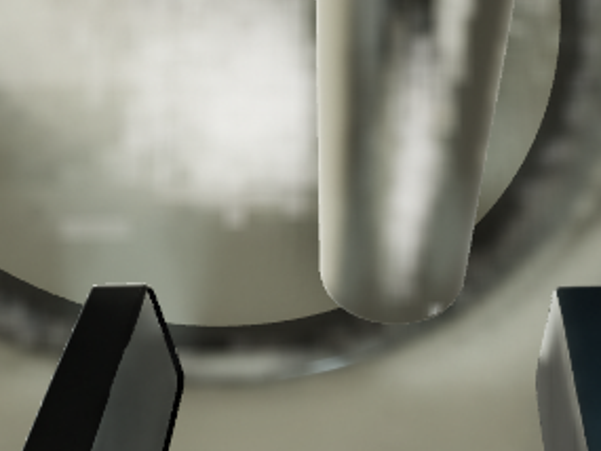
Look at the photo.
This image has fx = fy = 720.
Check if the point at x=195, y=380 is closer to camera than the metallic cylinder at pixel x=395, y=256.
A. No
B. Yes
A

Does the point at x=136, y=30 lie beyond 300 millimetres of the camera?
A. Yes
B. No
B

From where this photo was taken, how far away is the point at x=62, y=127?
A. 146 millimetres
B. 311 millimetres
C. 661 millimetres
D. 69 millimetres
A

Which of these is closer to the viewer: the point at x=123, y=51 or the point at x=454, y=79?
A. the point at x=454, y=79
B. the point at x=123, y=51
A

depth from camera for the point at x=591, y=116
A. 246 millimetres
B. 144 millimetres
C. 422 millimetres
B

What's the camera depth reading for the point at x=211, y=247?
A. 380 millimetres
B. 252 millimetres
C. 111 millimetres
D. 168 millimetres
D

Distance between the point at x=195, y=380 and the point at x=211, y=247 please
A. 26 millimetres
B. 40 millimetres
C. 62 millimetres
B

